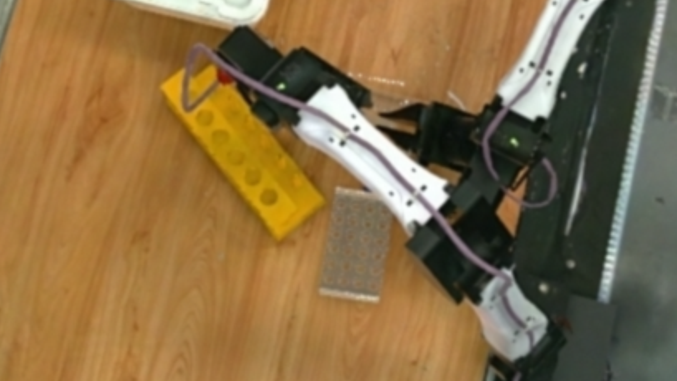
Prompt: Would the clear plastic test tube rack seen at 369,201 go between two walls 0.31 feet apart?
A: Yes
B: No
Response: A

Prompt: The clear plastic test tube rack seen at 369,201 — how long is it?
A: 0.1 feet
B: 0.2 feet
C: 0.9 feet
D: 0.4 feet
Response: D

